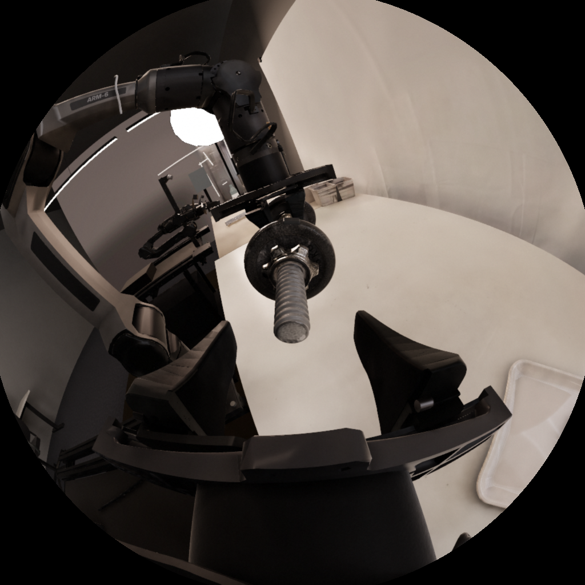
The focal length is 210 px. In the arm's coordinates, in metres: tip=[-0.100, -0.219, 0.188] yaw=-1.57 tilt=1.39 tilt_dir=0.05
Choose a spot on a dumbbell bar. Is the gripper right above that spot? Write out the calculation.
Dumbbell bar: pixel (292, 313)
Spot straight below the gripper: (342, 418)
Offset right in the image ≈ 0.001 m
Offset up in the image ≈ 0.012 m
Image right, in the arm's axes = (cos(yaw), sin(yaw)) = (cos(-1.57), sin(-1.57)) = (0.001, -1.000)
Image up, in the arm's axes = (-sin(yaw), cos(yaw)) = (1.000, 0.001)
Move = offset right × image right + offset up × image up = 0.001 × (0.001, -1.000) + 0.012 × (1.000, 0.001) = (0.012, -0.001) m
New position = tip + move = (-0.100, -0.219) + (0.012, -0.001) = (-0.088, -0.220) m
Length of the move = √(0.012² + (-0.001)²) = 0.012 m
Lined up (within 0.02 m)? 0.012 < 0.02, so yes
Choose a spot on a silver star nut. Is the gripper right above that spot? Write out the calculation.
Silver star nut: pixel (311, 271)
Spot straight below the gripper: (342, 418)
Offset right in the image ≈ 0.017 m (measured in the arm's xy plane; from this camera angle, the point appears left of the landing spot)
Offset up in the image ≈ 0.081 m
Image right, in the arm's axes = (cos(yaw), sin(yaw)) = (cos(-1.57), sin(-1.57)) = (0.001, -1.000)
Image up, in the arm's axes = (-sin(yaw), cos(yaw)) = (1.000, 0.001)
Move = offset right × image right + offset up × image up = 0.017 × (0.001, -1.000) + 0.081 × (1.000, 0.001) = (0.081, -0.017) m
New position = tip + move = (-0.100, -0.219) + (0.081, -0.017) = (-0.019, -0.236) m
Length of the move = √(0.081² + (-0.017)²) = 0.083 m
Lined up (within 0.02 m)? 0.083 ≥ 0.02, so no
